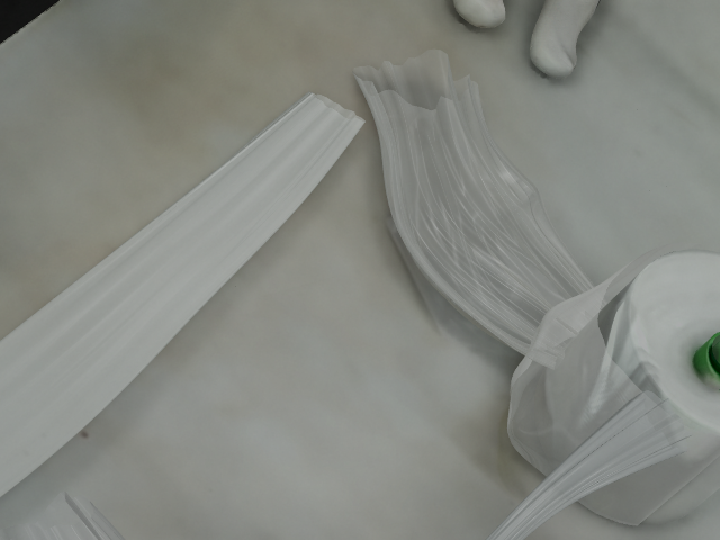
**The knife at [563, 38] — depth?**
approximately 6 feet

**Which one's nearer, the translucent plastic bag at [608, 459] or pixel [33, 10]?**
the translucent plastic bag at [608, 459]

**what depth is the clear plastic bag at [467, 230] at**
approximately 5 feet

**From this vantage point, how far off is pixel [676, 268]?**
approximately 5 feet

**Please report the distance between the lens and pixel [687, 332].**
approximately 5 feet

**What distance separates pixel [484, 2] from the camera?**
approximately 6 feet

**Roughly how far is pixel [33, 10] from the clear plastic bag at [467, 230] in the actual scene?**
approximately 2 feet

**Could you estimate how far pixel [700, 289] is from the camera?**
approximately 5 feet

